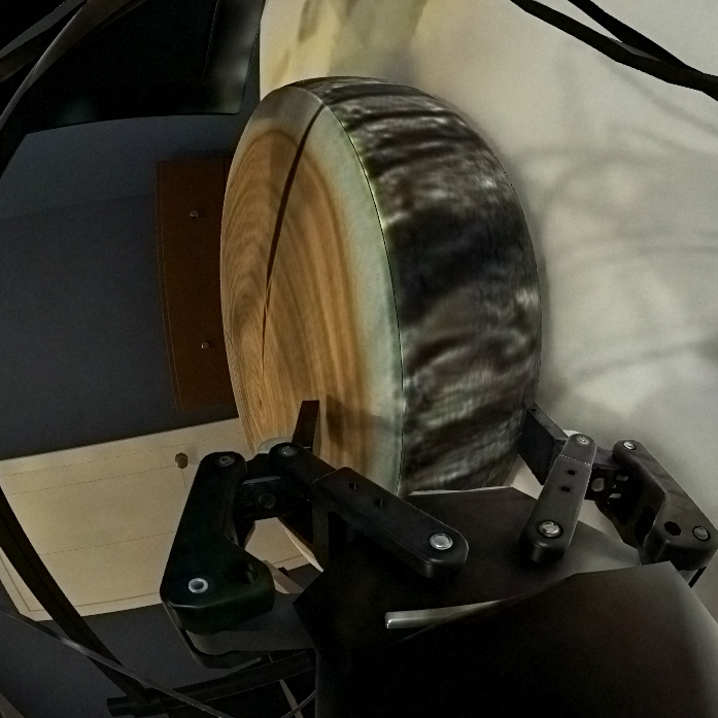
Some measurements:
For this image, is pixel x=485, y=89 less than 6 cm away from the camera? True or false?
false
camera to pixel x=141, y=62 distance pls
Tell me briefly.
Seen from the camera, pixel x=141, y=62 lies at a depth of 12.1 cm.
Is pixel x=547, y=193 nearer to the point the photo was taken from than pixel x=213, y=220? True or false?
true
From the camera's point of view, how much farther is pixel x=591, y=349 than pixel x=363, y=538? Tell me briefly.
Pixel x=591, y=349 is more remote from the camera than pixel x=363, y=538 by 5.3 cm.
